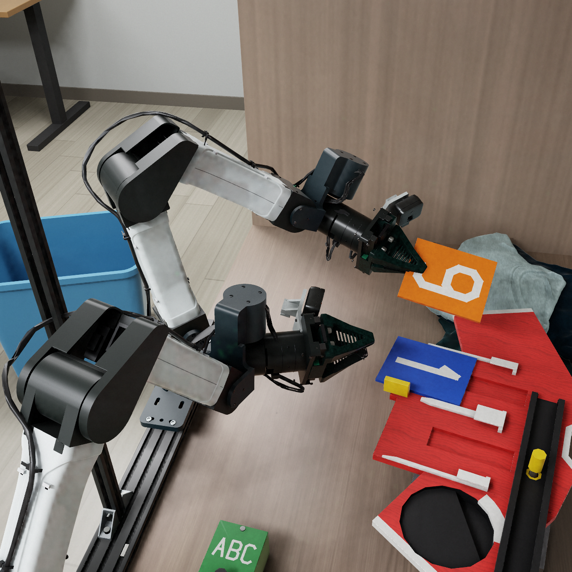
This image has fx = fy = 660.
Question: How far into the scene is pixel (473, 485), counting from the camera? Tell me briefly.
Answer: It's roughly 32.1 in from the lens.

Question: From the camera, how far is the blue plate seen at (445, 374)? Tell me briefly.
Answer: 38.1 in from the camera.

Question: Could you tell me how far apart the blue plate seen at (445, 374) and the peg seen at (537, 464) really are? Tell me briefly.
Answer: Best guess: 7.8 in.

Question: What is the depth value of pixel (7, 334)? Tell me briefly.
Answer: Close to 81.8 in.

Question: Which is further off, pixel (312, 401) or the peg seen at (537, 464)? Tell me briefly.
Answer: Pixel (312, 401) is the farther one.

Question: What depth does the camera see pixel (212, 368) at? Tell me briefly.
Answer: 30.8 in, roughly.

